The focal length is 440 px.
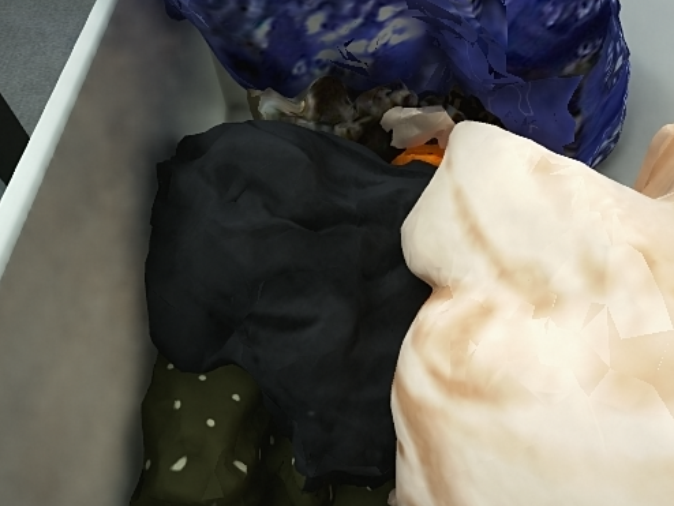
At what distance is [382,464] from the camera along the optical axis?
0.178 metres

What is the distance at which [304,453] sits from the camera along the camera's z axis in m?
0.160

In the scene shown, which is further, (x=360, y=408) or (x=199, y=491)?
(x=360, y=408)

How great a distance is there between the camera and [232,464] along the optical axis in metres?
0.160

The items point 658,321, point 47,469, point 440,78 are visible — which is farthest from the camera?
point 440,78

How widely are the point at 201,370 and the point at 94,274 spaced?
0.181ft

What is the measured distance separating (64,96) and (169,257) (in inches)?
2.70

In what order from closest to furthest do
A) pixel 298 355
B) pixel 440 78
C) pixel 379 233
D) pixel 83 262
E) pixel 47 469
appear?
pixel 47 469, pixel 83 262, pixel 298 355, pixel 379 233, pixel 440 78

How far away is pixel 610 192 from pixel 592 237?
0.013 metres

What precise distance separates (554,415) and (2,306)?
5.04 inches

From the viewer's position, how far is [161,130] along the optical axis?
0.213 meters

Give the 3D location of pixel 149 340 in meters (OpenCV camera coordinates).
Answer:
(-0.074, 0.035, 0.182)

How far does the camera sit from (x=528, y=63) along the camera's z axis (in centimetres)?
18.0

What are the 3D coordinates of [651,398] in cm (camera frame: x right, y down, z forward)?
(6.2, 2.9, 8.4)

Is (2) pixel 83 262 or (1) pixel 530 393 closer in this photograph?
(1) pixel 530 393

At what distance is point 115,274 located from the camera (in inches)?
6.22

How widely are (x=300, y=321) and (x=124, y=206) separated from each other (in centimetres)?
7.8

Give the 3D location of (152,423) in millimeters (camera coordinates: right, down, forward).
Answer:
(-66, 61, 166)

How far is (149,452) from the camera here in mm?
165

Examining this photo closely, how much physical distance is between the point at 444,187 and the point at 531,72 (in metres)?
0.073

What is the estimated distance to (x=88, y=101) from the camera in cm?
14.8

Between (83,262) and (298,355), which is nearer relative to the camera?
(83,262)

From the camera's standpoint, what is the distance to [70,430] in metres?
0.127
